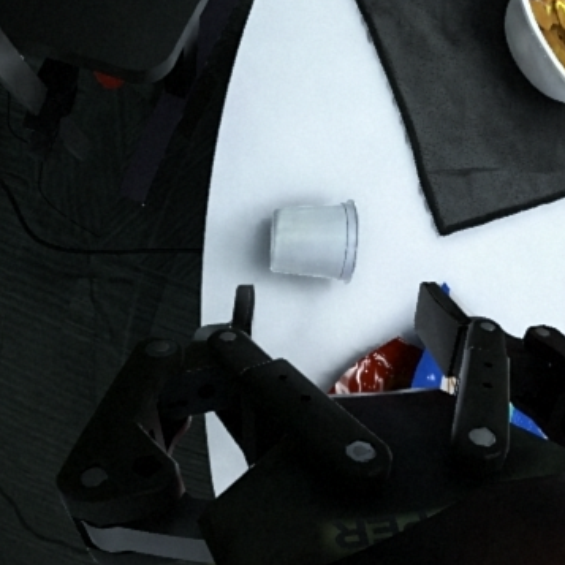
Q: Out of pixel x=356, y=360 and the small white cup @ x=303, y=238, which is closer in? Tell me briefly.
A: The nearer one is the small white cup @ x=303, y=238.
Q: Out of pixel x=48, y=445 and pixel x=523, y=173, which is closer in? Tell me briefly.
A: The nearer one is pixel x=523, y=173.
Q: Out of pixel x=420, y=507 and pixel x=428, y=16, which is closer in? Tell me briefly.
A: The nearer one is pixel x=420, y=507.
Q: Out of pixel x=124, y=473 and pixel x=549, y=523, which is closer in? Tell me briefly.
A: The nearer one is pixel x=549, y=523.
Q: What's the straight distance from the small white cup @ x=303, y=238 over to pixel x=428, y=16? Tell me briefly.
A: Just about 21.9 cm.
